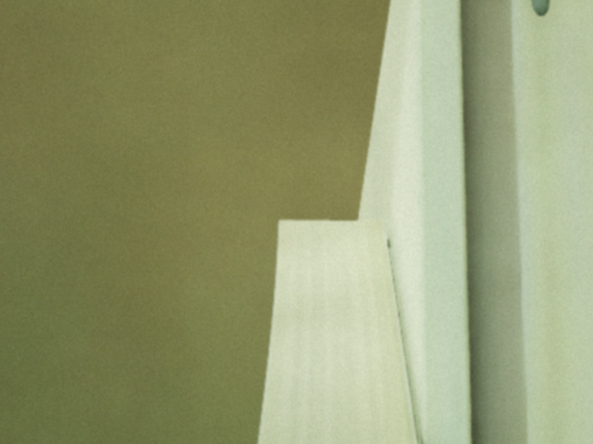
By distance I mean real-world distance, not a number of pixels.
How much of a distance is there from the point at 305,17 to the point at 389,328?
0.560 m

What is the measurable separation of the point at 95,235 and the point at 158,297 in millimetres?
63

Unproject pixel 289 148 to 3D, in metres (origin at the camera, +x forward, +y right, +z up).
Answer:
(0.731, -0.005, 0.052)

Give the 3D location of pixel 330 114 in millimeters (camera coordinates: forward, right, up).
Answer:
(736, 24, 77)

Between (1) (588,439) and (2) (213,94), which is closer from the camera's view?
(1) (588,439)

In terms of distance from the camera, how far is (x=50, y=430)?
0.692m

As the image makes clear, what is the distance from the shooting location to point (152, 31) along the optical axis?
75.5cm

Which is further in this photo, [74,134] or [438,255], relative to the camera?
[74,134]

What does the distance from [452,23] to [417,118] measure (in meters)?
0.021

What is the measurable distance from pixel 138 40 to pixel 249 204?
147 millimetres

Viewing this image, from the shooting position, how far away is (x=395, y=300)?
0.232 metres

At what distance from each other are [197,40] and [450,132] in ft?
1.891

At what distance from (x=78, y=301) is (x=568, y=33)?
1.786 ft

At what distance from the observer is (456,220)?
191 mm

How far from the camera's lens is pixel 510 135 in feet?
0.692

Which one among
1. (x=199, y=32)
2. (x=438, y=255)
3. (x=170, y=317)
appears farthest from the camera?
(x=199, y=32)

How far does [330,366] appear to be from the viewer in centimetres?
20.5

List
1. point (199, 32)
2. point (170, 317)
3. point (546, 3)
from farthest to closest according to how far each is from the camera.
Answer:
point (199, 32)
point (170, 317)
point (546, 3)

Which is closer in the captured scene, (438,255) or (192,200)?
(438,255)

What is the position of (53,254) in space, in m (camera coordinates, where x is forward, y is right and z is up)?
(0.720, -0.168, -0.023)

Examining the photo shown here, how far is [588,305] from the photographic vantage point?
201 millimetres

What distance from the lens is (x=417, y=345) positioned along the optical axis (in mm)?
192

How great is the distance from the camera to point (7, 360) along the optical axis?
0.704m
